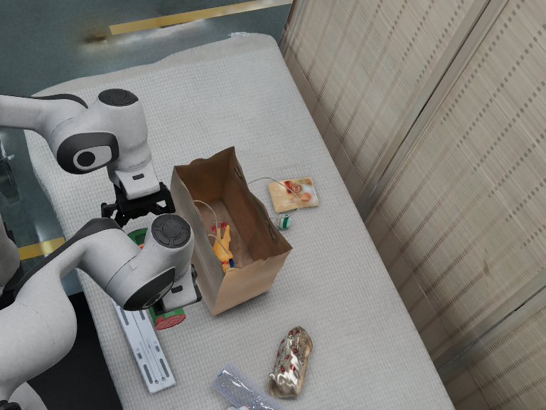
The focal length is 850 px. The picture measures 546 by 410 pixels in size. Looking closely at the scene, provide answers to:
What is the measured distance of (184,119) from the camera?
223.3 cm

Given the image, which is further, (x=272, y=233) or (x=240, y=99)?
(x=240, y=99)

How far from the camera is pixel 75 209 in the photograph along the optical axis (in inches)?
81.53

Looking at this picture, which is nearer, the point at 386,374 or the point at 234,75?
the point at 386,374

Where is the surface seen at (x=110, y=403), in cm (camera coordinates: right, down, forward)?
(-46.9, 57.1, 244.3)

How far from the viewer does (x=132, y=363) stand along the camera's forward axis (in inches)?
75.99

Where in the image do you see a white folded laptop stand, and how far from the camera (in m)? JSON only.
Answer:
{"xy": [134, 329], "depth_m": 1.949}

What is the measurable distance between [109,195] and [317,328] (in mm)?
608

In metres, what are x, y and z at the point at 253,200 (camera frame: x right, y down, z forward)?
(-0.044, -0.010, 1.899)

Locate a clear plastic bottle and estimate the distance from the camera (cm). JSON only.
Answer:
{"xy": [233, 379], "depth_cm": 188.6}

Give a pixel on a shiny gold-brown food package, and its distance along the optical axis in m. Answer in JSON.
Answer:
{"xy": [288, 376], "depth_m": 1.922}

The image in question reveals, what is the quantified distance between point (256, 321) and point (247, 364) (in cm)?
10.9

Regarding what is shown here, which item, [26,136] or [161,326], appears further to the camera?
[26,136]

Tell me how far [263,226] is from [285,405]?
1.364ft

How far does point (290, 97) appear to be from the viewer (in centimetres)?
231.9

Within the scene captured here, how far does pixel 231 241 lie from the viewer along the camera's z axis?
2.101m

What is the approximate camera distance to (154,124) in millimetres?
2212

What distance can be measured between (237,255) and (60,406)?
76.3 centimetres

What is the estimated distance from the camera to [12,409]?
117.4cm

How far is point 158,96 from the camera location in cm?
225.1
